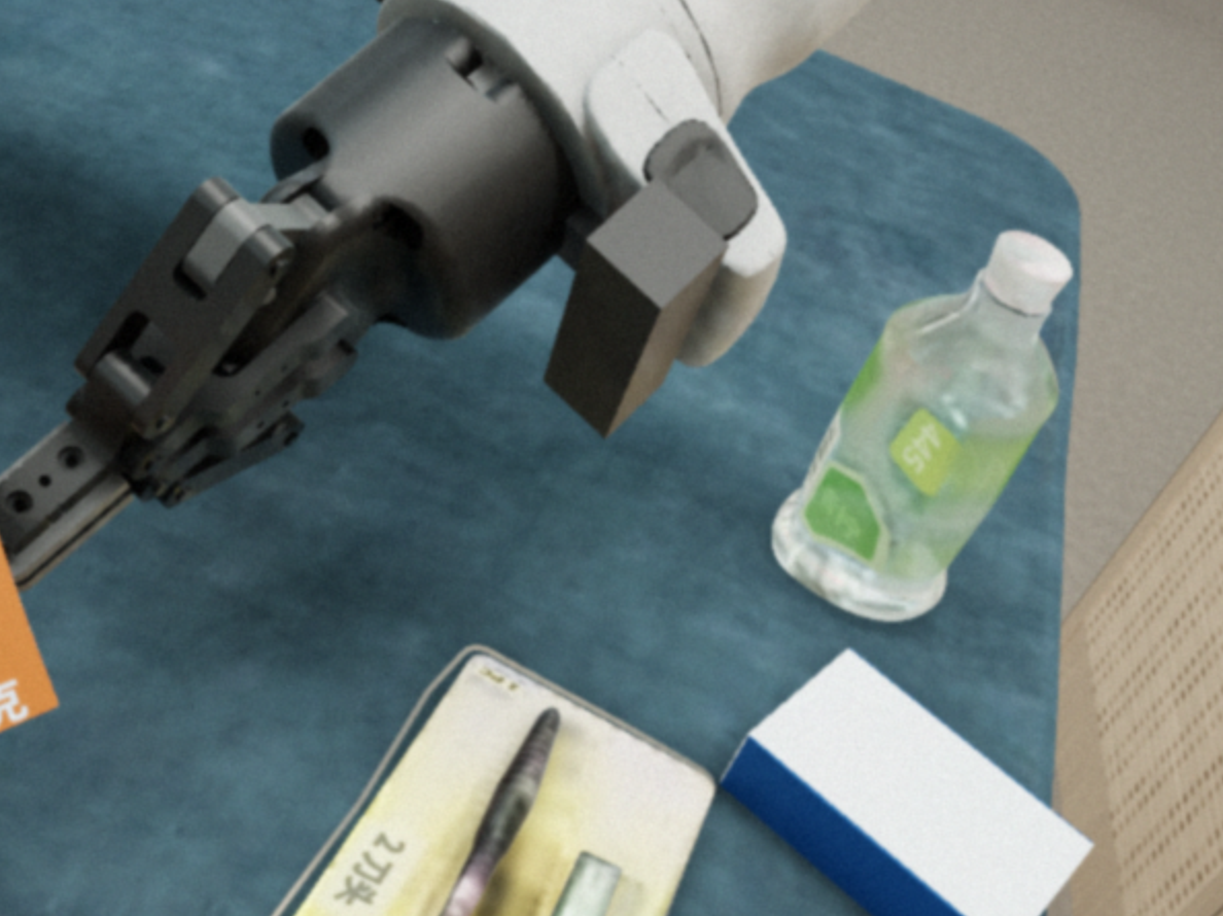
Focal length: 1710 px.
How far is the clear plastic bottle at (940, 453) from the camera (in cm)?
60.1
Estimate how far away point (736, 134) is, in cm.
90.4
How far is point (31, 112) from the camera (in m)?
0.71
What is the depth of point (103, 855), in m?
0.46
